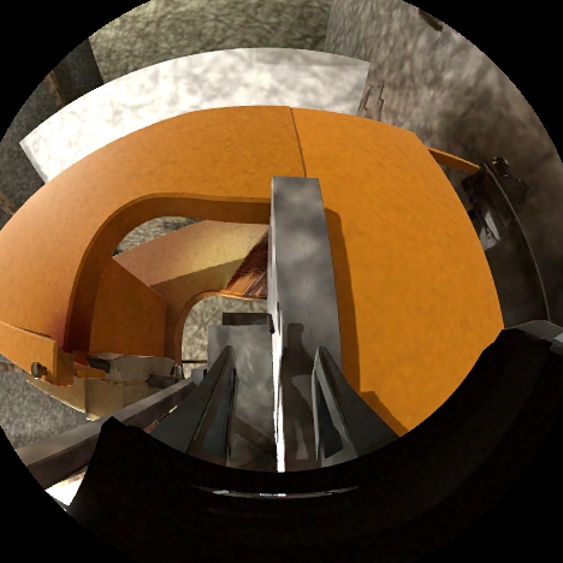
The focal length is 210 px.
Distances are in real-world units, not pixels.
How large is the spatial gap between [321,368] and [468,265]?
319 millimetres

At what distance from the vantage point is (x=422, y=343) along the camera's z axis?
19.7cm

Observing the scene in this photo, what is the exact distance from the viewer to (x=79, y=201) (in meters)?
0.235

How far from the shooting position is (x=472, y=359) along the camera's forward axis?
19.1cm

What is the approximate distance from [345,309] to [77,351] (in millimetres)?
340

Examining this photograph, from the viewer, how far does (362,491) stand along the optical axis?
10 mm

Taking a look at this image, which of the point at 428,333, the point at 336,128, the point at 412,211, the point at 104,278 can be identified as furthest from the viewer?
the point at 336,128

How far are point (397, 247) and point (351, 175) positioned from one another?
129 mm

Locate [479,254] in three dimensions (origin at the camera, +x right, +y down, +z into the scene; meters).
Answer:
(0.341, -0.048, 0.255)

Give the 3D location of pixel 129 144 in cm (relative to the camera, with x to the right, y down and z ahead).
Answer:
(-30.3, -27.7, 29.0)

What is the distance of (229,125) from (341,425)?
0.430 meters

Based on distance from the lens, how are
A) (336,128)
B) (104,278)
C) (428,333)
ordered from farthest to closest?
(336,128)
(104,278)
(428,333)

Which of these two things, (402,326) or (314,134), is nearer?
(402,326)

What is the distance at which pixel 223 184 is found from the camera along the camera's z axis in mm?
249

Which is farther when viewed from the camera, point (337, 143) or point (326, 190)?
point (337, 143)

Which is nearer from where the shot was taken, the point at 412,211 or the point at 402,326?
the point at 402,326

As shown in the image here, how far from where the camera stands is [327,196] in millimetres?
258

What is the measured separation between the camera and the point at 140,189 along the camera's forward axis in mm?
243

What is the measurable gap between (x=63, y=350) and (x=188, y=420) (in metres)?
0.263

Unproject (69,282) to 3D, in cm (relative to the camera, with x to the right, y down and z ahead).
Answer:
(-28.4, 0.0, 18.5)

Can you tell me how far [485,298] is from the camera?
225mm

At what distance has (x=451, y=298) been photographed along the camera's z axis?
0.219 m

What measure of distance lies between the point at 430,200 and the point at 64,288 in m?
0.571
